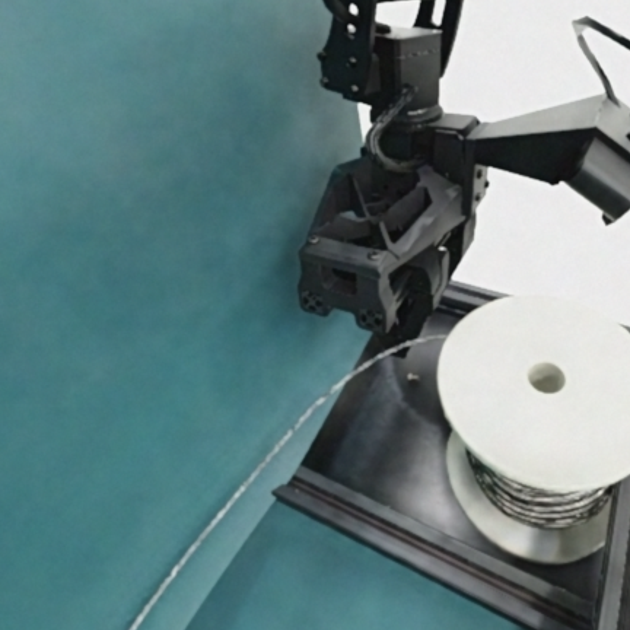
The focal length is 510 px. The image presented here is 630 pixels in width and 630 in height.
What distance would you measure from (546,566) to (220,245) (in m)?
0.222

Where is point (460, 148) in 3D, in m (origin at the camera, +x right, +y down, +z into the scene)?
(0.066, -0.076, 0.217)

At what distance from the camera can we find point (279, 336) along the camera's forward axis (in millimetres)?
306

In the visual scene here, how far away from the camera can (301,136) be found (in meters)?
0.272

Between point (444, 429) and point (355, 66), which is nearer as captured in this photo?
point (355, 66)

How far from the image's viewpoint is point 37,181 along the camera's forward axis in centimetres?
17.6

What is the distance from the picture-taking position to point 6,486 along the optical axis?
0.205 metres

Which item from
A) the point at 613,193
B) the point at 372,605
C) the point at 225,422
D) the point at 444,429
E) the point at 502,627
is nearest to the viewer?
the point at 613,193

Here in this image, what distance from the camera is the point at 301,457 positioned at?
0.304 meters

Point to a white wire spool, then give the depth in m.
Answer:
(519, 365), 0.234 m

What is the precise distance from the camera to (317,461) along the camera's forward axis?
1.062 feet

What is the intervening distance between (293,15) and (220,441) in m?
0.217

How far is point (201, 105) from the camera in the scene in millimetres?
215

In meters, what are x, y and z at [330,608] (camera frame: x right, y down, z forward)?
(0.011, 0.135, 0.264)

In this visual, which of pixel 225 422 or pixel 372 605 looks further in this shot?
pixel 225 422

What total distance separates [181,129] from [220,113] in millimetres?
22

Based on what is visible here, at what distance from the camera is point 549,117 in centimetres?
20.1

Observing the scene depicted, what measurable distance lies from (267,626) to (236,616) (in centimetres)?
1.6
